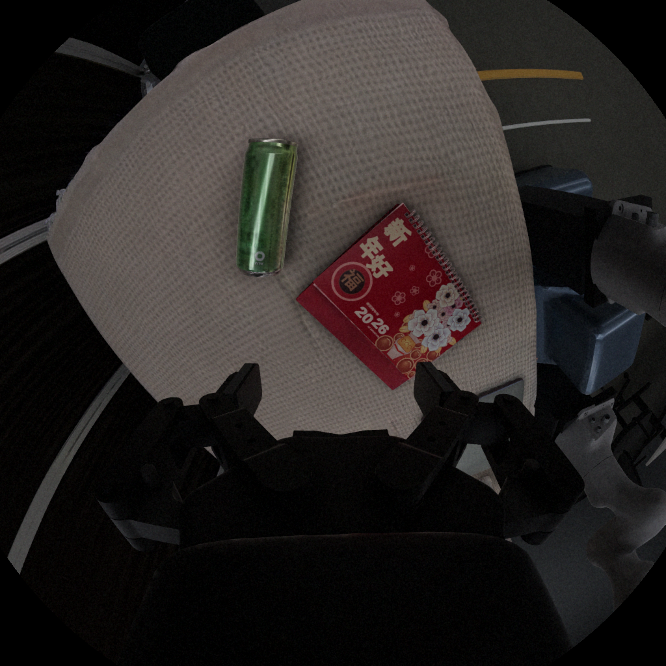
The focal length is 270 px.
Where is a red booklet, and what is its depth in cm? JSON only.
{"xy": [380, 279], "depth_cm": 31.6}
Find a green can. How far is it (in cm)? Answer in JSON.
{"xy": [270, 183], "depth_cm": 22.9}
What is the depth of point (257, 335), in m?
0.38
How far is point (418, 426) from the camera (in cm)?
7.5
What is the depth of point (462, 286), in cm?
32.9
